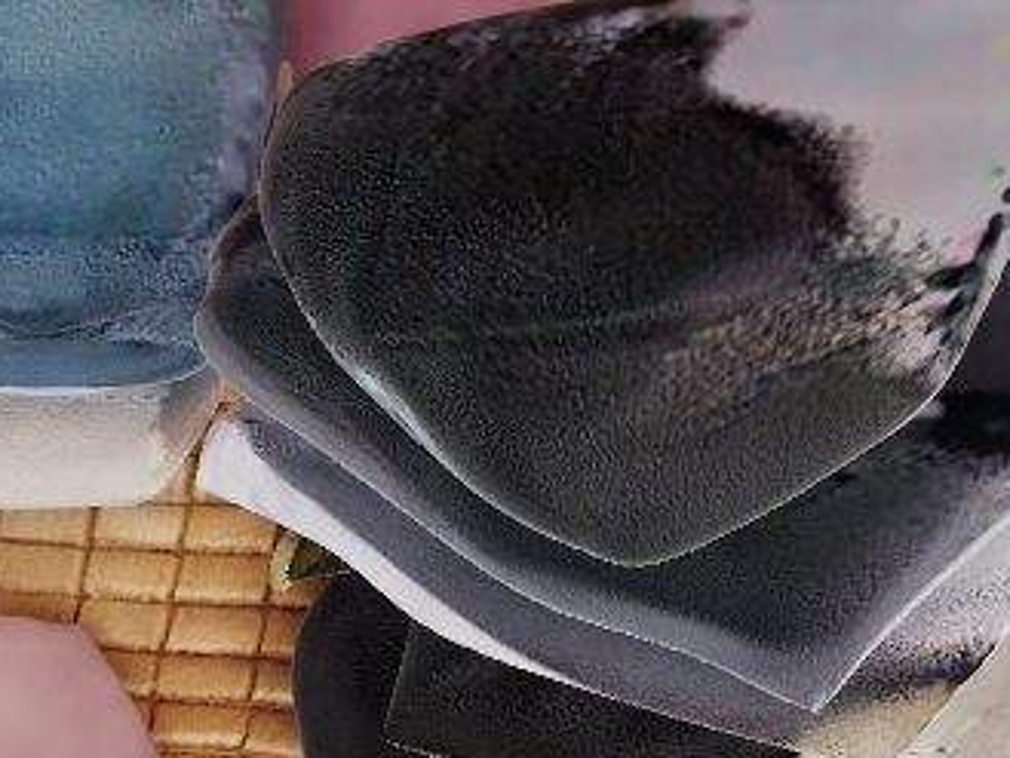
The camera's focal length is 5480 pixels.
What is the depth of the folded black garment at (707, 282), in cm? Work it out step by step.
True span ≈ 23.6 cm
Edge pixels: (289, 282), (996, 282)
Span in pixels = 996 - 289 = 707 px
Depth = focal length · true span / span in pixels = 5480 · 23.6 / 707 = 182.9 cm
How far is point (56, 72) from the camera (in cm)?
206.9
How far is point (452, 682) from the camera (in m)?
1.912
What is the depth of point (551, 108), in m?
1.835
